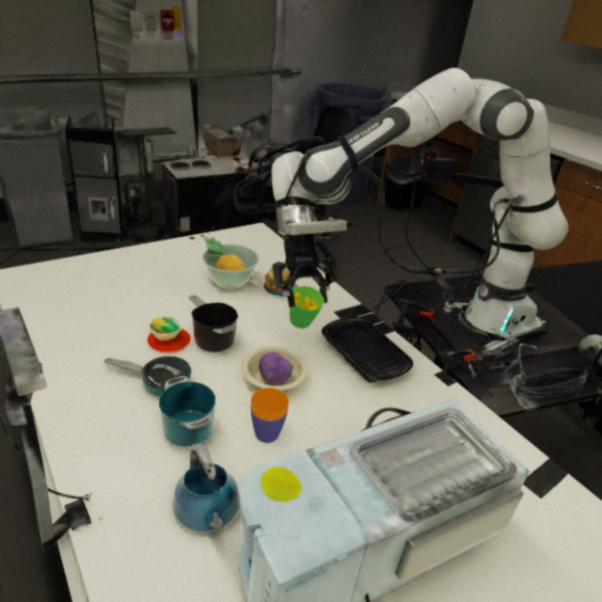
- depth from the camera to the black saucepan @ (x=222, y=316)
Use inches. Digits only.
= 54.0
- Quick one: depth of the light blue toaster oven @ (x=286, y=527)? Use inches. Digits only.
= 27.4
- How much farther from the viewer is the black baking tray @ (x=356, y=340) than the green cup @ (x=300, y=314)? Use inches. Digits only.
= 9.1
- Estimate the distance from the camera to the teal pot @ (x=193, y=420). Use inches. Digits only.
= 39.7
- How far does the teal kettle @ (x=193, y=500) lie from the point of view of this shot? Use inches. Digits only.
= 34.7
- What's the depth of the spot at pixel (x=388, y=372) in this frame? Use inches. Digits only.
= 50.1
